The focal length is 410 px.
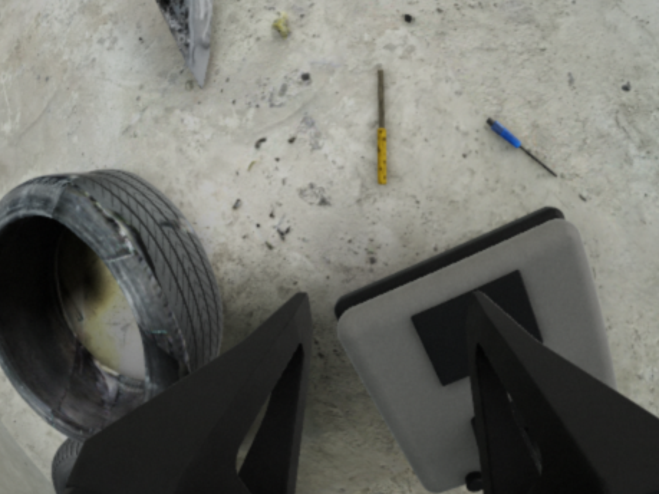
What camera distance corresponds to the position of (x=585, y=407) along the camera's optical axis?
0.166ft

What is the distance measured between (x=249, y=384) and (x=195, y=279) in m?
0.758

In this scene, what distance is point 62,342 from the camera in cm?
100.4

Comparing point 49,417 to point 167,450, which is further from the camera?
point 49,417

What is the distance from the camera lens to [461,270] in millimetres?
656

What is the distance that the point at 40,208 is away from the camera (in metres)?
0.646

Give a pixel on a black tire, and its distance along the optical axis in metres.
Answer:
[10, 240], 0.829 metres

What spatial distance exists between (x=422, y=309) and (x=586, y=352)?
0.331 m

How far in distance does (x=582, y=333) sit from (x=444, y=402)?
0.936ft

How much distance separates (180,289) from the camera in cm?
71.6

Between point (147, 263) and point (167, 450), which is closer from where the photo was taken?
point (167, 450)

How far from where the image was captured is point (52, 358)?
95.1 cm

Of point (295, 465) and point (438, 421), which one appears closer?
point (295, 465)

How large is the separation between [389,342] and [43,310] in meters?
0.979

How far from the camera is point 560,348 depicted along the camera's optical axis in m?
0.640

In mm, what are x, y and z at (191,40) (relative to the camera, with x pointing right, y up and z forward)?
(-296, 424, 750)

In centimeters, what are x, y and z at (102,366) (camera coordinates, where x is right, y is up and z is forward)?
(-65.0, -32.9, 101.1)

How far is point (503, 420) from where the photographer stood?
89mm
